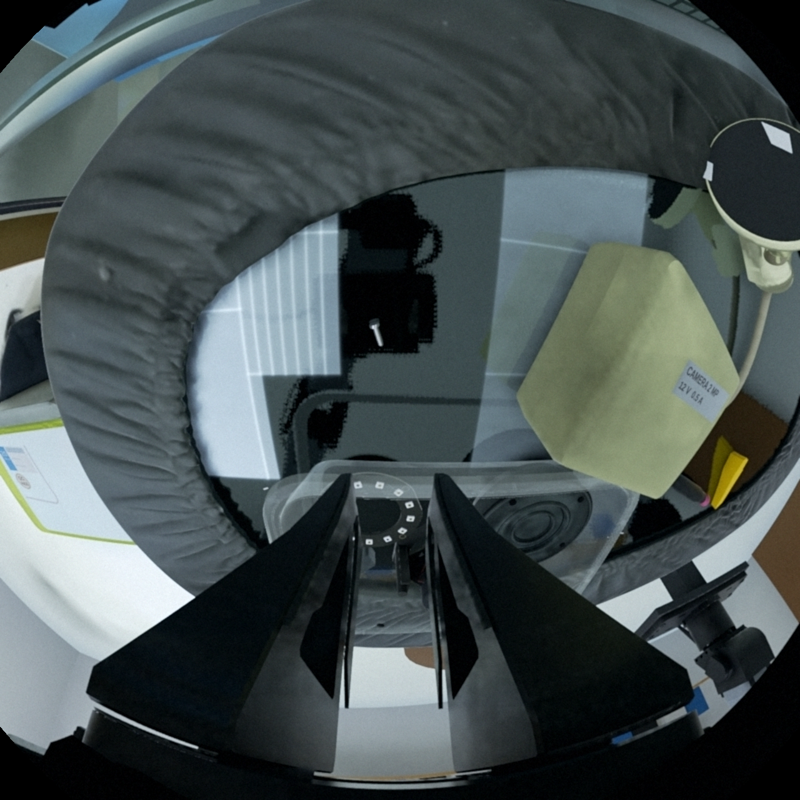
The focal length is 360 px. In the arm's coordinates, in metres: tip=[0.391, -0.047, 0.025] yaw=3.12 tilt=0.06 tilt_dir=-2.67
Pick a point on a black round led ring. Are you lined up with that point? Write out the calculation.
Black round led ring: pixel (407, 508)
Going straight down, the gripper lands at: (384, 388)
Offset right in the picture ≈ 0.010 m
Offset up in the picture ≈ -0.066 m
Picture right, in the arm's axes = (cos(yaw), sin(yaw)) = (cos(3.12), sin(3.12)) = (-1.000, 0.022)
Picture up, in the arm's axes = (-sin(yaw), cos(yaw)) = (-0.022, -1.000)
Move = offset right × picture right + offset up × picture up = 0.010 × (-1.000, 0.022) + (-0.066) × (-0.022, -1.000) = (-0.009, 0.066) m
New position = tip + move = (0.391, -0.047) + (-0.009, 0.066) = (0.382, 0.019) m
Length of the move = √((-0.009)² + 0.066²) = 0.067 m
Lined up (within 0.02 m)? 0.067 ≥ 0.02, so no
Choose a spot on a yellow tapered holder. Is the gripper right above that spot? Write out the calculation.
Yellow tapered holder: pixel (734, 462)
Going straight down, the gripper lands at: (384, 388)
Offset right in the picture ≈ 0.282 m
Offset up in the picture ≈ -0.069 m
Picture right, in the arm's axes = (cos(yaw), sin(yaw)) = (cos(3.12), sin(3.12)) = (-1.000, 0.022)
Picture up, in the arm's axes = (-sin(yaw), cos(yaw)) = (-0.022, -1.000)
Move = offset right × picture right + offset up × picture up = 0.282 × (-1.000, 0.022) + (-0.069) × (-0.022, -1.000) = (-0.280, 0.075) m
New position = tip + move = (0.391, -0.047) + (-0.280, 0.075) = (0.111, 0.028) m
Length of the move = √((-0.280)² + 0.075²) = 0.290 m
Lined up (within 0.02 m)? 0.290 ≥ 0.02, so no
